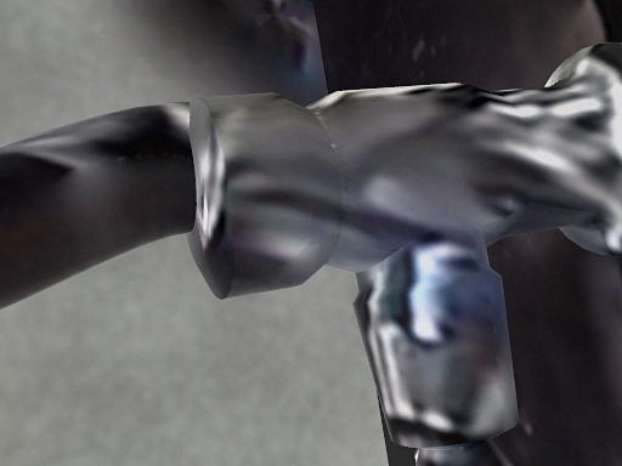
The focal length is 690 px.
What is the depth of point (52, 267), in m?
0.090
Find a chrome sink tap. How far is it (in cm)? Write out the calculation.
Location: (544, 165)
Opposite edges: (403, 86), (403, 445)
Span in the image = 445 - 86 = 359 px
Physical span ≈ 5.6 cm
Distance = focal length × physical span / span in the image = 690 × 5.6 / 359 = 10.8 cm
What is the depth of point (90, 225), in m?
0.092
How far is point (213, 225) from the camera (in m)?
0.094
